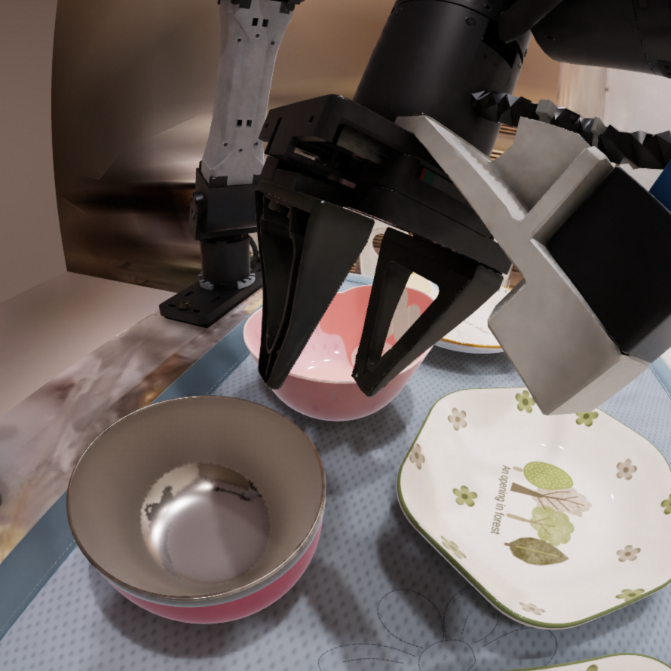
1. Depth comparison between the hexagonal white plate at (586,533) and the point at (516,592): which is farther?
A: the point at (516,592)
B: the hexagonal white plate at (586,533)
B
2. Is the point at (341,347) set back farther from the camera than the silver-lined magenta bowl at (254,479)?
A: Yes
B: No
A
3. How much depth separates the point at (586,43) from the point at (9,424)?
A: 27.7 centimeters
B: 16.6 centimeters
B
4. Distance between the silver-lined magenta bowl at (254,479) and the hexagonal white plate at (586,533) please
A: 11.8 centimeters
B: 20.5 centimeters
B
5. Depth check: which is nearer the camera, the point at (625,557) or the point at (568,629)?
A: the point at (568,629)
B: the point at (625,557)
A
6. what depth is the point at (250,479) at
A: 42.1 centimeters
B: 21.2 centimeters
B
